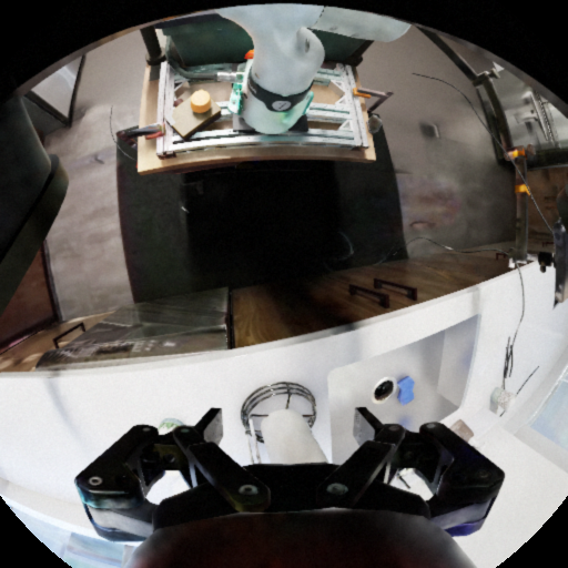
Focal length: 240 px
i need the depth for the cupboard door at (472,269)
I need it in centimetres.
Roughly 87.3 cm
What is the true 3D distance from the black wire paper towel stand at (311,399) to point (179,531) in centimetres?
Roughly 48.2 cm
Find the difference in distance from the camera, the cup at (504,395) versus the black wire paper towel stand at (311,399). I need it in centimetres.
Roughly 19.5 cm
